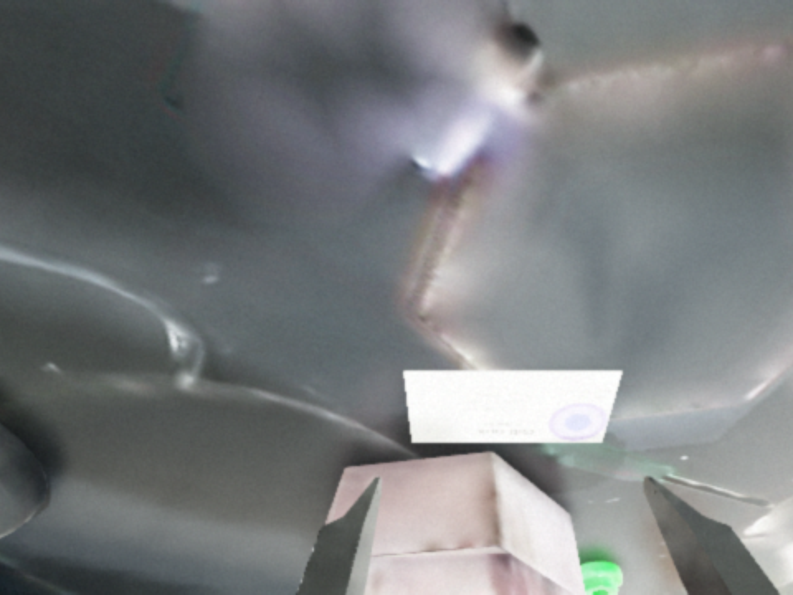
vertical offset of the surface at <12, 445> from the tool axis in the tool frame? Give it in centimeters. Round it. Down: 1 cm.
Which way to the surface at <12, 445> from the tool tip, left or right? Left.
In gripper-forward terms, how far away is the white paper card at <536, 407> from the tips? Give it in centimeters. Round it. 3 cm.
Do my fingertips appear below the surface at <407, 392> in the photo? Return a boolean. True.
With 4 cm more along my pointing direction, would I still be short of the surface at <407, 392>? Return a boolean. False
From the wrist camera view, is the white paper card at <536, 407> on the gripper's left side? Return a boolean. False
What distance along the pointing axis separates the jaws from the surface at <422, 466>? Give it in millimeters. 39 mm.
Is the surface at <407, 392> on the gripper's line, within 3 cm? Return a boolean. False
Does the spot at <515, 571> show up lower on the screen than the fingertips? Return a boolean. True.
